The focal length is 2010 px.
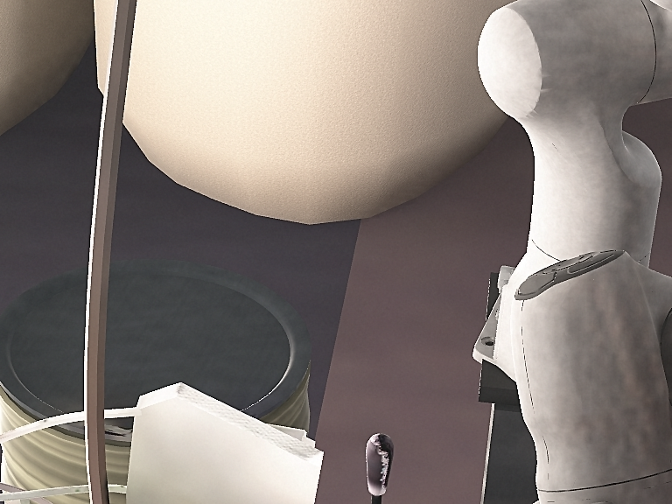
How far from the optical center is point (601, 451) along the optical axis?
116.9cm

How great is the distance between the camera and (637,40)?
5.461ft

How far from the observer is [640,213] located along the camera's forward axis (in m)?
1.756

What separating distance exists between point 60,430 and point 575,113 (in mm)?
523

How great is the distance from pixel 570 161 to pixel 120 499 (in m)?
0.494

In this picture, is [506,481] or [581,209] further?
[506,481]

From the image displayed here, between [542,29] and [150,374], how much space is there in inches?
18.99

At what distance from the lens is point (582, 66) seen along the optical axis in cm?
164.5

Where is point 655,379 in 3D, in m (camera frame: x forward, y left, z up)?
(1.182, -0.188, -0.075)

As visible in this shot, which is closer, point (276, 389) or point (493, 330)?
point (276, 389)

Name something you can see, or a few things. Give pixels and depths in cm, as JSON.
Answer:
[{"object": "shiny lever knob", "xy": [377, 452], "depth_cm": 150.0}]

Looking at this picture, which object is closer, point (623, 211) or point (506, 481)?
point (623, 211)

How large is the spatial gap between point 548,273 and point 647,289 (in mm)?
63

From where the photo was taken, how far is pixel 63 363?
1831 mm

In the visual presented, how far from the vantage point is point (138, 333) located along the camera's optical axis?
73.99 inches

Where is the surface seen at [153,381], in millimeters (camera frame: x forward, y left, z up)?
(1814, 164, -117)

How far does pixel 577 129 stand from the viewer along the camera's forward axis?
168.3 cm

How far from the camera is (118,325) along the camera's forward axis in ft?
6.198
